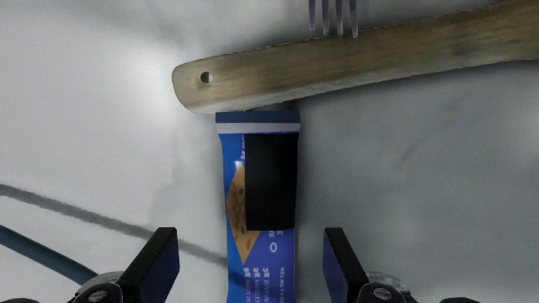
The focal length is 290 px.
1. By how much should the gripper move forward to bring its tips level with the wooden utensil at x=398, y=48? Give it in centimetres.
5.6
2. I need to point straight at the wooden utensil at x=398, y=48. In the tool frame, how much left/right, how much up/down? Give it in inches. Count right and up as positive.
[+3.2, +3.4]
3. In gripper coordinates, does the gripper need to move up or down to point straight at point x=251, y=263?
down
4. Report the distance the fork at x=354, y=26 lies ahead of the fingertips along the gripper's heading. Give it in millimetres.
8
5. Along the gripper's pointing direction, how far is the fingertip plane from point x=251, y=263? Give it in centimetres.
5.2
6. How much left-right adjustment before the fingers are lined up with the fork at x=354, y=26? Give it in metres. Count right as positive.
+0.042
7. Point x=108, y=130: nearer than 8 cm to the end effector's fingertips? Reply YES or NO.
NO
